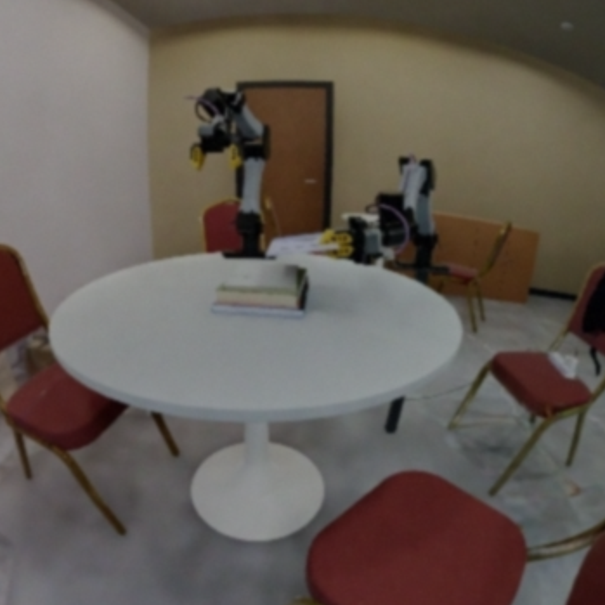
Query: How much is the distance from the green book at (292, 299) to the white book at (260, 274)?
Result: 13.8 centimetres
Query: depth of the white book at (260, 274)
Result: 79.4 centimetres
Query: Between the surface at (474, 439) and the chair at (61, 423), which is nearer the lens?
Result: the chair at (61, 423)
